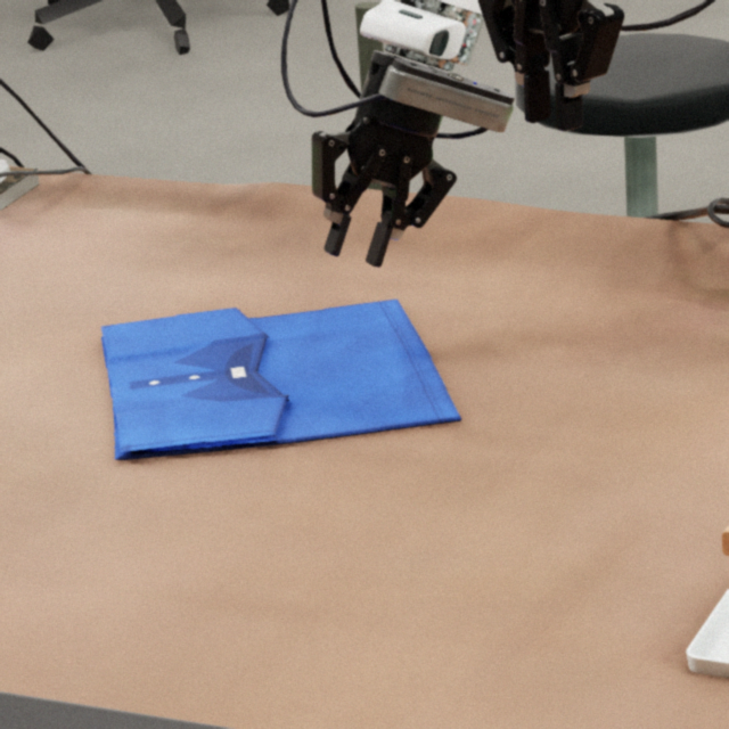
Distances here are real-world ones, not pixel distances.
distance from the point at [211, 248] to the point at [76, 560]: 0.70 m
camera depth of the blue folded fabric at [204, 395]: 2.32 m
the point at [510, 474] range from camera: 2.15 m
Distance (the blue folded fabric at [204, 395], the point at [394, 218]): 0.23 m
